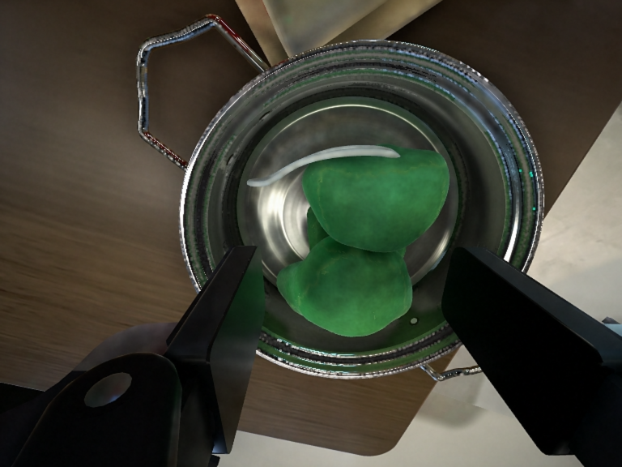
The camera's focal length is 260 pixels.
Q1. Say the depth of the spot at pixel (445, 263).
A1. I'd say 105 millimetres.

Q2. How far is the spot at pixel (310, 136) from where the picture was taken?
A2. I'd estimate 91 millimetres.

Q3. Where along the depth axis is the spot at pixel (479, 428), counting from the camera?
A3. Estimated at 1220 millimetres.

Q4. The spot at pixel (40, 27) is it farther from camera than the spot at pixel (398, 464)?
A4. No.

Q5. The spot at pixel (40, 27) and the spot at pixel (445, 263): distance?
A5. About 158 millimetres, straight-line.

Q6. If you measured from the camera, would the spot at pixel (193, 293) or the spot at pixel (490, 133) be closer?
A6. The spot at pixel (490, 133), it seems.

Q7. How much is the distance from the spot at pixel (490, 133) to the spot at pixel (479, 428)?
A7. It comes to 1650 millimetres.

